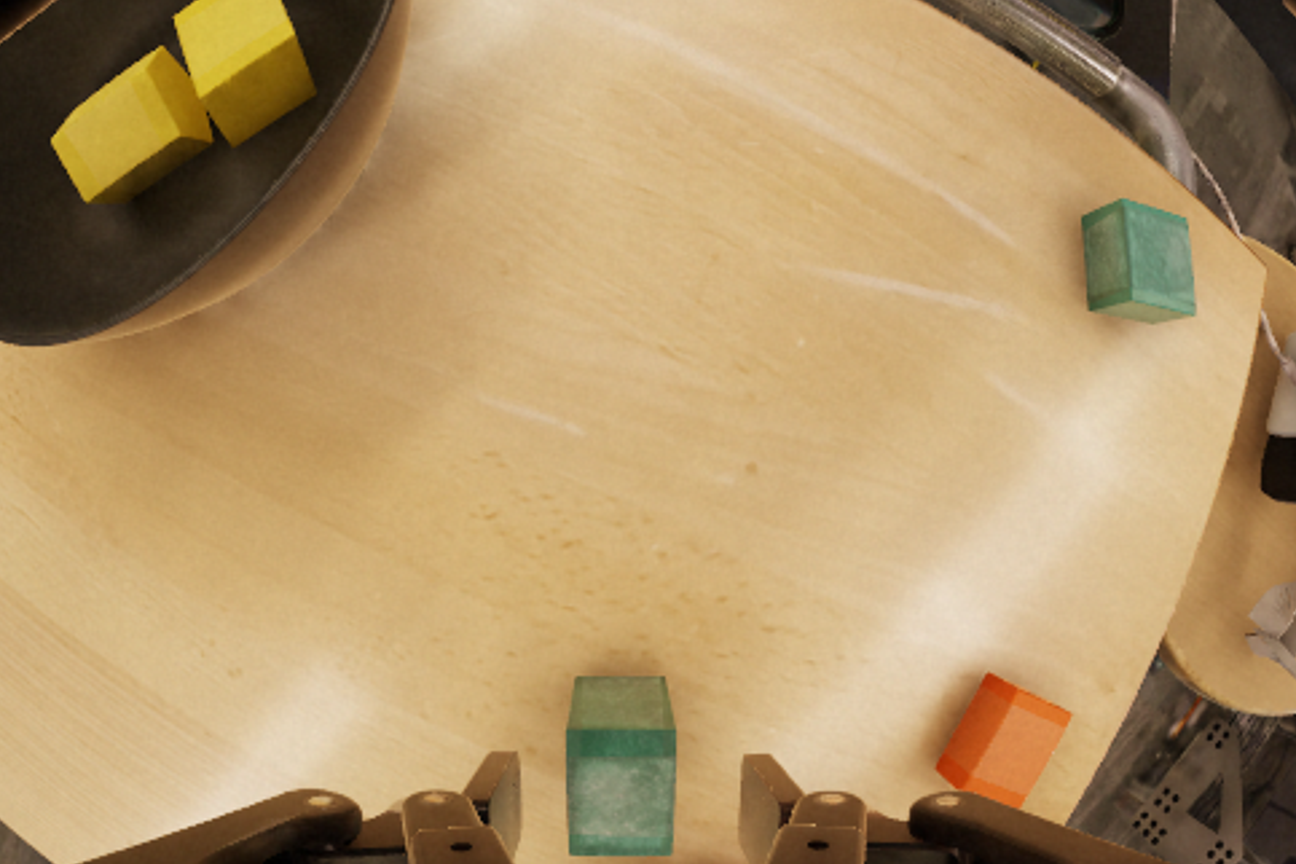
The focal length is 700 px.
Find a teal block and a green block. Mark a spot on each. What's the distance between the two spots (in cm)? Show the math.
Teal block: at (1157, 269), depth ≈ 16.3 cm
Green block: at (631, 749), depth ≈ 15.9 cm
Offset in the image plane ≈ 21.2 cm
Depth offset = 16.3 - 15.9 = 0.4 cm
Total distance = sqrt(offset in the image plane^2 + depth offset^2) = sqrt(21.2^2 + 0.4^2) = 21.2 cm
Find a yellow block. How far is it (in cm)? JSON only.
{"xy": [167, 130], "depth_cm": 15.5}
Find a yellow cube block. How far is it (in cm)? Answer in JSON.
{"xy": [240, 12], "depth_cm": 14.5}
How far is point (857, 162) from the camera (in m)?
0.185
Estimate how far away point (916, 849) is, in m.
0.094
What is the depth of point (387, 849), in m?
0.097
